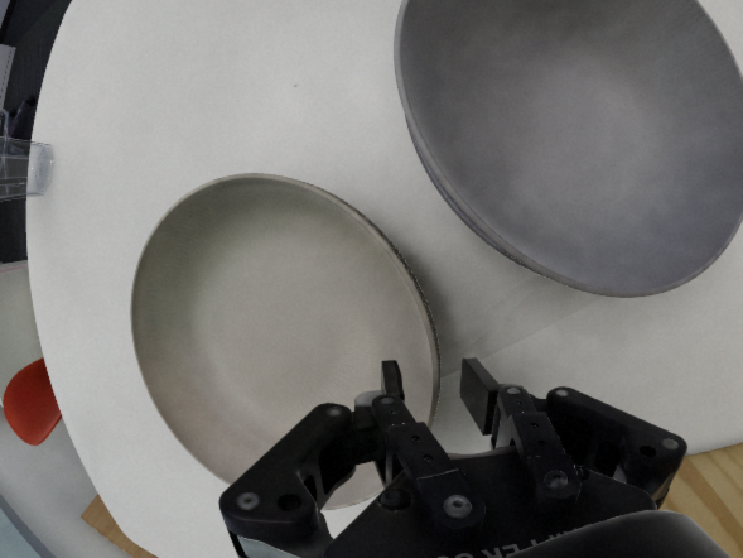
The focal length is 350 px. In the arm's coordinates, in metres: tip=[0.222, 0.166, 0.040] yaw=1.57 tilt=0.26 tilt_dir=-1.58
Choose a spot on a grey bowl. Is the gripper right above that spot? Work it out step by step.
Grey bowl: pixel (613, 82)
Spot straight below the gripper: (431, 371)
Gap right in the picture ≈ 0.106 m
Gap up in the picture ≈ 0.164 m
Picture right, in the arm's axes = (cos(yaw), sin(yaw)) = (cos(1.57), sin(1.57)) = (0.001, 1.000)
Picture up, in the arm's axes = (-sin(yaw), cos(yaw)) = (-1.000, 0.001)
Move = gap right · picture right + gap up · picture up = 0.106 · (0.001, 1.000) + 0.164 · (-1.000, 0.001) = (-0.164, 0.106) m
Target = tip + move = (0.222, 0.166) + (-0.164, 0.106) = (0.058, 0.272) m
Distance to move = √((-0.164)² + 0.106²) = 0.195 m
Lined up (within 0.02 m)? 0.195 ≥ 0.02, so no
